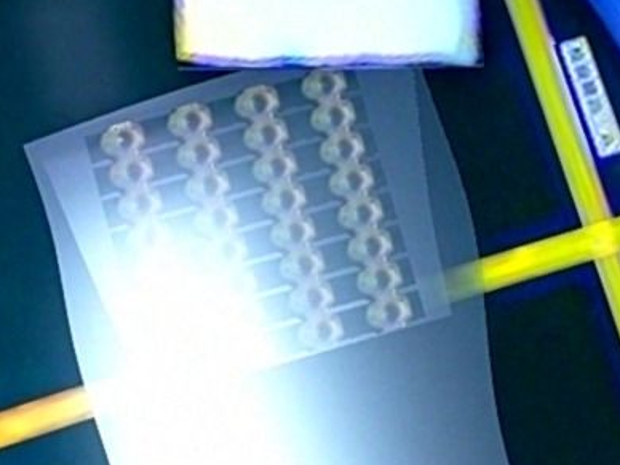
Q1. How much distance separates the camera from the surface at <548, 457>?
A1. 33.6 inches

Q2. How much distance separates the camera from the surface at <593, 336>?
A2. 33.9 inches

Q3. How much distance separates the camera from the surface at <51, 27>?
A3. 34.9 inches

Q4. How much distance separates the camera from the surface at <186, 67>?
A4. 34.2 inches

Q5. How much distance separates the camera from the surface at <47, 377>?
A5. 33.9 inches

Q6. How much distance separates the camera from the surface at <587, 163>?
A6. 34.4 inches

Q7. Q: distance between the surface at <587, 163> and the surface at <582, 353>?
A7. 3.7 inches

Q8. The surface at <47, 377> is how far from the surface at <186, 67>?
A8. 6.5 inches

